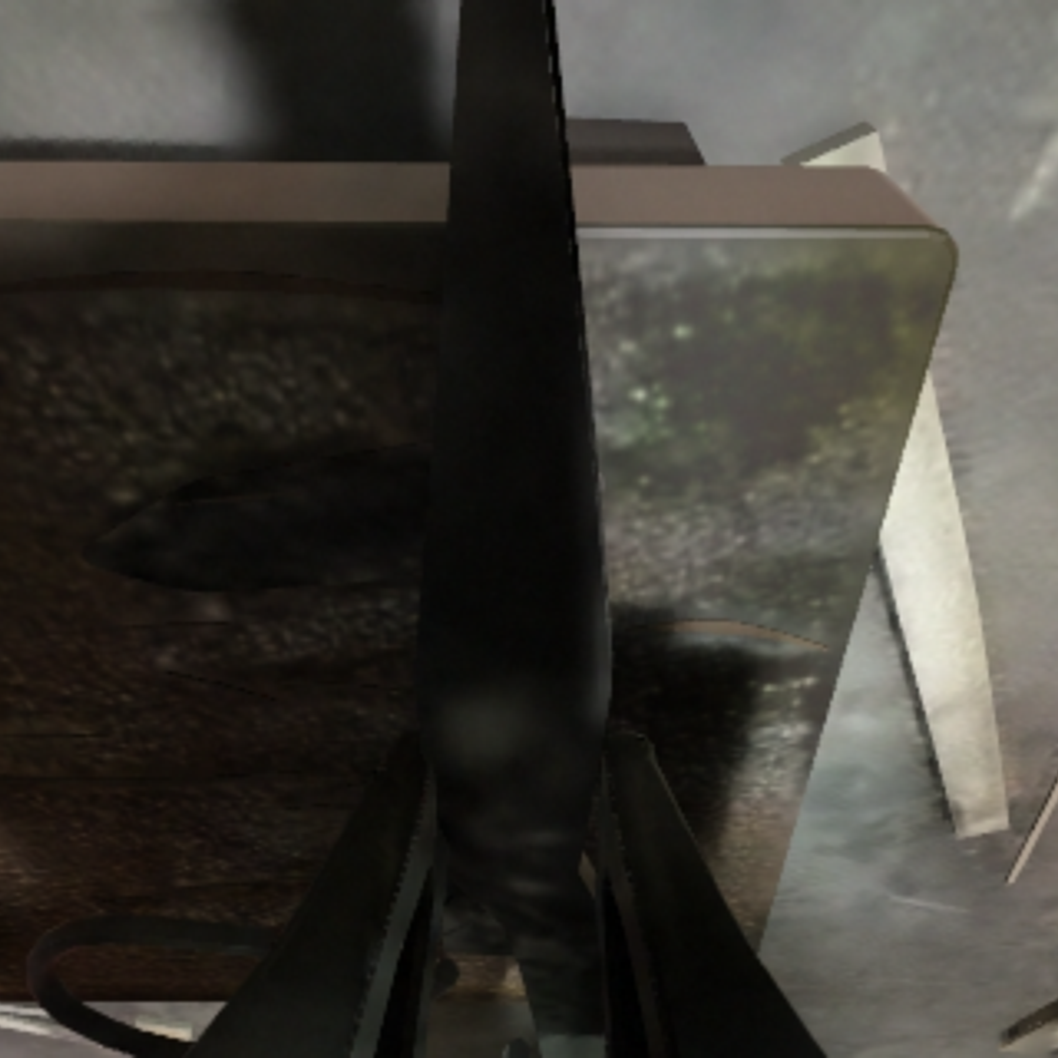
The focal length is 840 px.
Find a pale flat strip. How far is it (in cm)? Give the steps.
Location: (917, 504)
Endpoints: (896, 614), (976, 598)
Size in the image = √((976 - 896)² + (614 - 598)²) = 82 px
Real size ≈ 2.2 cm
Distance = focal length · real size / size in the image = 840 · 2.2 / 82 = 22.5 cm
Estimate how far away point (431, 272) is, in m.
0.082
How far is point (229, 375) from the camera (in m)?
0.089
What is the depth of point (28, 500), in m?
0.100
